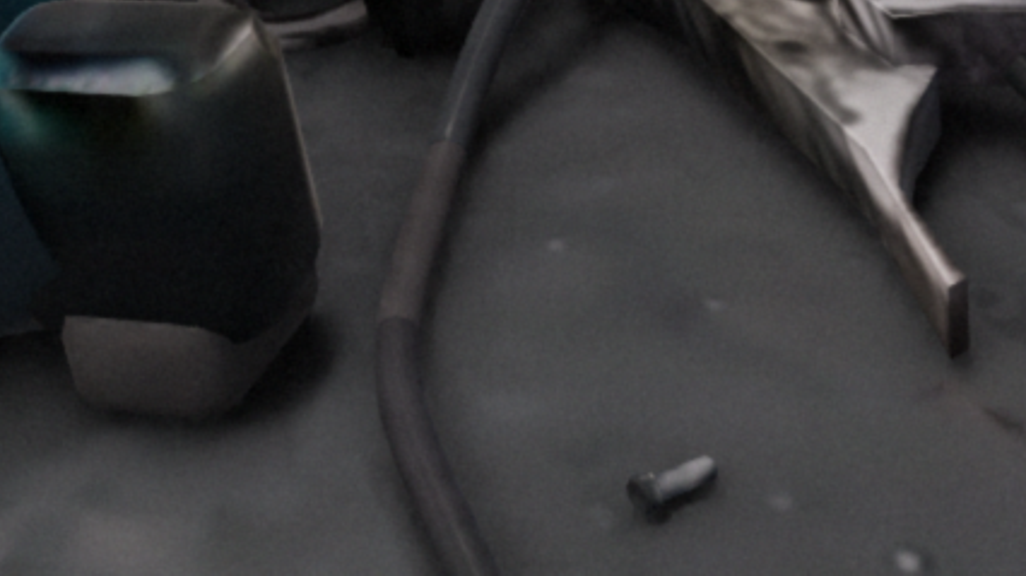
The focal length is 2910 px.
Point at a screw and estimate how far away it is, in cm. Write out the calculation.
Pixel: (682, 480)
Edge pixels: (631, 500), (712, 459)
Size in pixels = √((712 − 631)² + (500 − 459)²) = 91 px
Real size ≈ 1.4 cm
Distance from the camera = focal length × real size ÷ size in pixels = 2910 × 1.4 ÷ 91 = 44.8 cm
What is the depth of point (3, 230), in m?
0.458
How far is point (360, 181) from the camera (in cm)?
53.4
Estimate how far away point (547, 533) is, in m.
0.437
